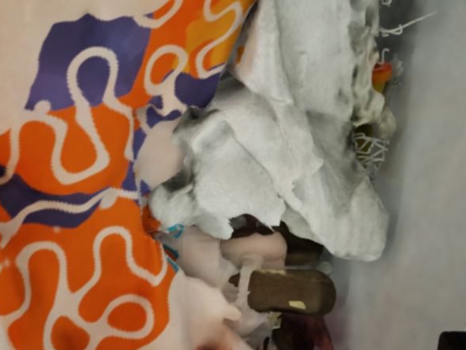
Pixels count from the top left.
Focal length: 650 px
* **TCP lateral offset to the white towel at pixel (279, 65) (m):** 0.033 right
* **in-plane offset from the tool axis to point (155, 336) (m):** 0.016 left, 0.087 down
* **move to point (53, 91) in tool frame (m):** 0.048 left, 0.019 up, 0.127 forward
* **the brown toy at pixel (319, 294) distance (gripper tips) (m):** 0.209
* **point (306, 251) offset left or right of the fingertips (m):** 0.055 right
* **depth of the white towel (m):** 0.250
* **point (306, 251) forward distance from tips along the approach axis (m):** 0.206
